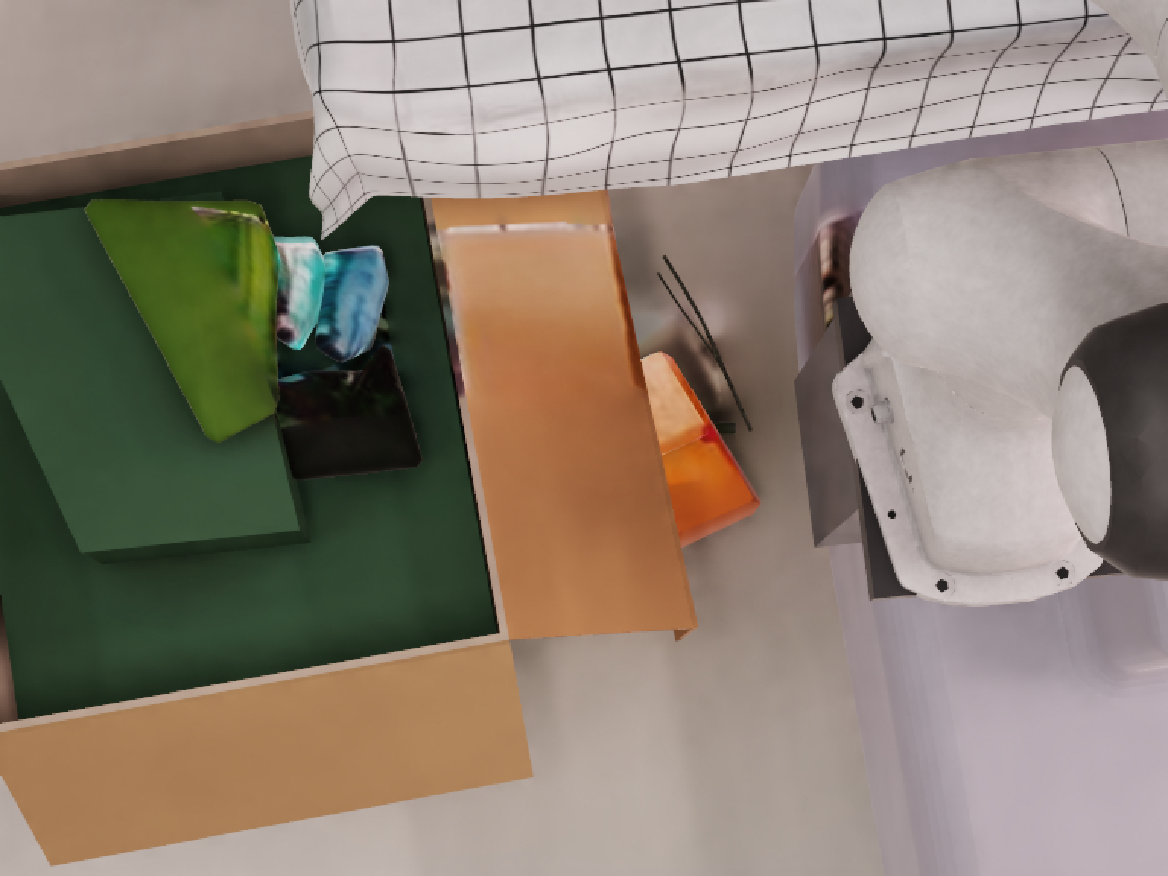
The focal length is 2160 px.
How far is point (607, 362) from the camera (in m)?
1.71
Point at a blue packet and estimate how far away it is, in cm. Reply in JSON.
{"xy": [344, 303], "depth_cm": 169.3}
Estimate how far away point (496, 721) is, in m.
1.71
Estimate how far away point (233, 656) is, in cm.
171.4
